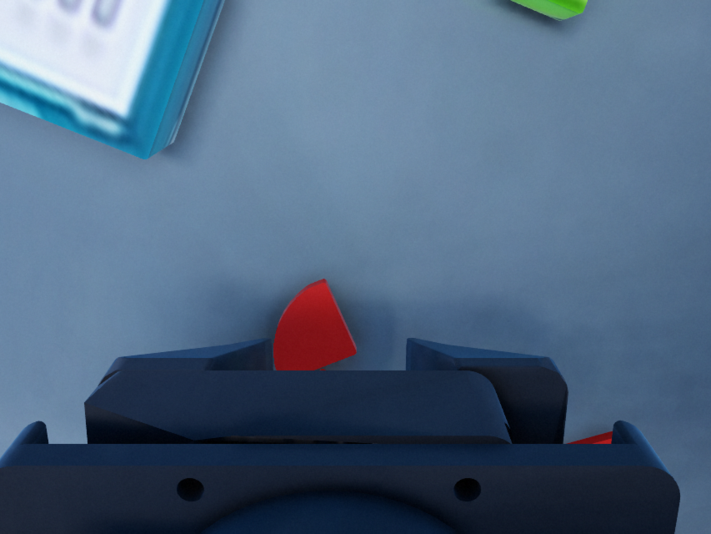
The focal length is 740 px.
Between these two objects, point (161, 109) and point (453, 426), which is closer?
point (453, 426)

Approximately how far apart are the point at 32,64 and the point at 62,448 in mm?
105

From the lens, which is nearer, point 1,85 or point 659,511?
point 659,511

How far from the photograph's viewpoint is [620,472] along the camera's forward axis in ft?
0.350

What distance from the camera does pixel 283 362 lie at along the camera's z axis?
227mm

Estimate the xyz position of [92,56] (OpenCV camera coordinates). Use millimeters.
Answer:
(-62, -50, 175)

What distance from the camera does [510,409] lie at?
136 mm

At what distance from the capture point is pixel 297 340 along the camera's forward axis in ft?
0.738

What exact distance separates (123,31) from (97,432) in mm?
97

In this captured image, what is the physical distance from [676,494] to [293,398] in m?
0.061

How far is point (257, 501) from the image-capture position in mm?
108

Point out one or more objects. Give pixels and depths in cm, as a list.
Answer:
- red quarter circle tile [312,324]: 22.4 cm

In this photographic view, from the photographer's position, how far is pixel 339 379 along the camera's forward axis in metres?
0.130

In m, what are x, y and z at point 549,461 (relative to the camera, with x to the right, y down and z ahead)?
(0.028, 0.028, 0.107)

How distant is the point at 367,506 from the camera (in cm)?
10.5

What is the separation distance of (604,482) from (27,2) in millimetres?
159

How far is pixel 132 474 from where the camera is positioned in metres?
0.106

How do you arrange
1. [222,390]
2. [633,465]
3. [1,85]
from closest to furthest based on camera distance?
1. [633,465]
2. [222,390]
3. [1,85]
